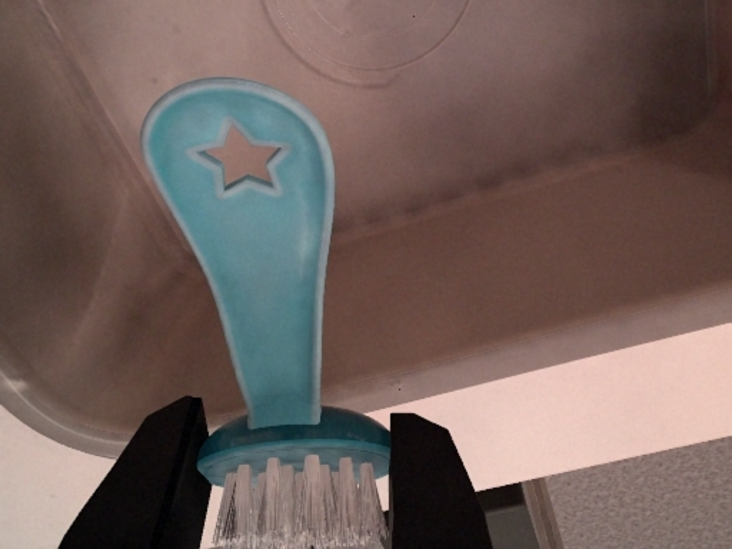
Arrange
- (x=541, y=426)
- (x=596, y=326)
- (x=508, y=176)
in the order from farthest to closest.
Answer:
1. (x=508, y=176)
2. (x=541, y=426)
3. (x=596, y=326)

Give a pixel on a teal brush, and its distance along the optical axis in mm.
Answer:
[256, 232], 115 mm

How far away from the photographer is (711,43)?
0.19 metres

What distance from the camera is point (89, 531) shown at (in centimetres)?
10.6

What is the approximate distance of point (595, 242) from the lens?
187mm

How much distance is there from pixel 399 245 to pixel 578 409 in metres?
0.07

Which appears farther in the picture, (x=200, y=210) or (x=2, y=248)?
(x=2, y=248)

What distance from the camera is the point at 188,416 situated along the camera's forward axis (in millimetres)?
129

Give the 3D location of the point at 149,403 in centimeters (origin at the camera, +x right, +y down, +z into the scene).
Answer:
(-6.4, 3.8, 19.4)

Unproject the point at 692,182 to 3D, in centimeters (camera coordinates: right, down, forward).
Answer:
(9.5, -2.7, 19.3)

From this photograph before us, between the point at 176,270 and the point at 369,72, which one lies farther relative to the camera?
the point at 176,270

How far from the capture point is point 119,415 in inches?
7.50

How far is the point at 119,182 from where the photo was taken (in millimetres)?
214

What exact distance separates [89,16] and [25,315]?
87 mm

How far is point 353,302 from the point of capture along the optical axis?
0.661 ft

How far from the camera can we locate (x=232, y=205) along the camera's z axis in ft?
0.37

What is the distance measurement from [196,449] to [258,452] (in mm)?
15

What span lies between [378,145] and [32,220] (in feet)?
0.34
